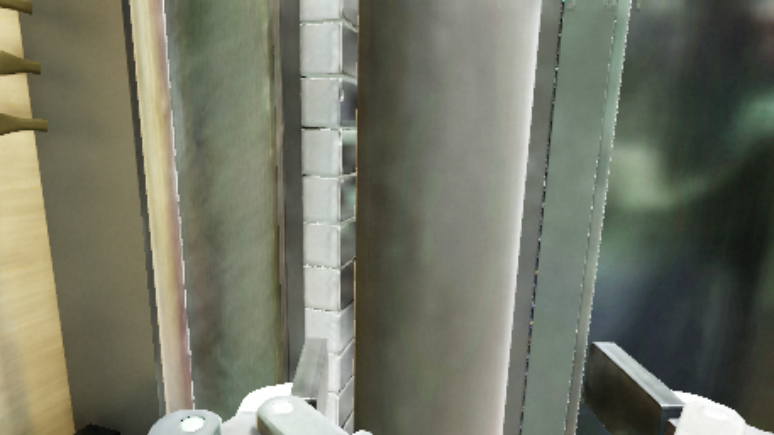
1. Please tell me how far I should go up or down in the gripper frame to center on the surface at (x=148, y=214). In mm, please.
up: 36 millimetres
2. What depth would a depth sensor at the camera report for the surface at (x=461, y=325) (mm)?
200 millimetres
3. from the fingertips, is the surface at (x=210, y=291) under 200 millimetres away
yes
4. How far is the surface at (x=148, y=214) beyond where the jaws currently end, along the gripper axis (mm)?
87 millimetres
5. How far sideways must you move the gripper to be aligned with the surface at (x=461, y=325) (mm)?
right: 11 millimetres
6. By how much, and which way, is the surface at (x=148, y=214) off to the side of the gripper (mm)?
left: 141 millimetres
